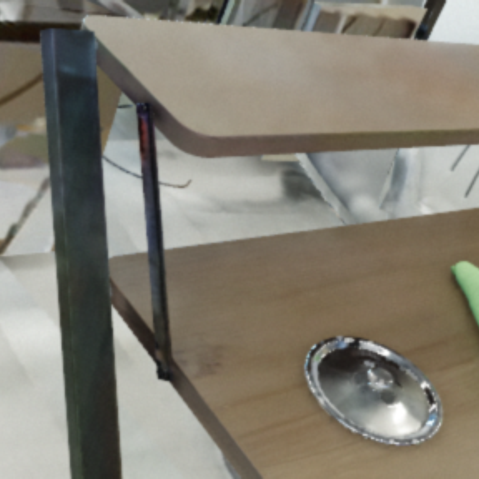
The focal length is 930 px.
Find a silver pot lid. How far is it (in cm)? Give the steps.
Position in the image: (355, 378)
Edges: (307, 357), (440, 424)
Span in the image = sqrt((440 - 307)**2 + (424 - 357)**2) = 149 px
Actual span ~ 9.7 cm
Distance = focal length * actual span / span in the image = 930 * 9.7 / 149 = 60.5 cm
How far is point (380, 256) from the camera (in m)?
0.76
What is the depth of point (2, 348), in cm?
148.3
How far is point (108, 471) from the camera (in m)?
0.60
